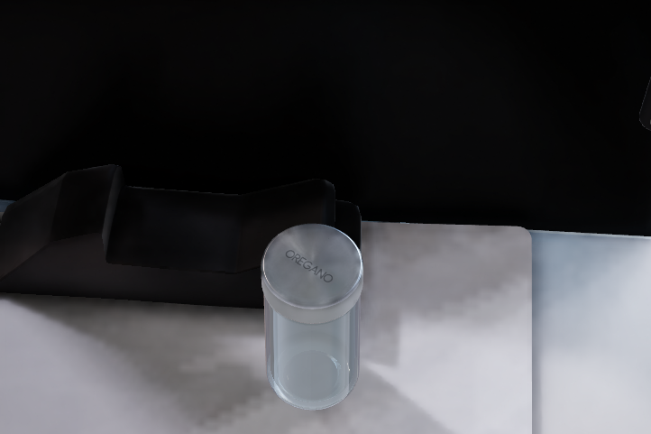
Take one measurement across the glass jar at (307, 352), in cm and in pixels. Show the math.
True span ≈ 4.2 cm
Endpoints: (265, 353), (359, 352)
Apparent span = √((359 − 265)² + (353 − 352)²) = 94 px
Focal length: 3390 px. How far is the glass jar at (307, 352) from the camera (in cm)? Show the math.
Depth = focal length × true span ÷ apparent span = 3390 × 4.2 ÷ 94 = 151.5 cm
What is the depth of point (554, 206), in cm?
160.1
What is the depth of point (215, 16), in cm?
153.3
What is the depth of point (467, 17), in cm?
153.6
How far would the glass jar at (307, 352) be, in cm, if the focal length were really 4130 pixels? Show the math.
Depth = focal length × true span ÷ apparent span = 4130 × 4.2 ÷ 94 = 184.5 cm
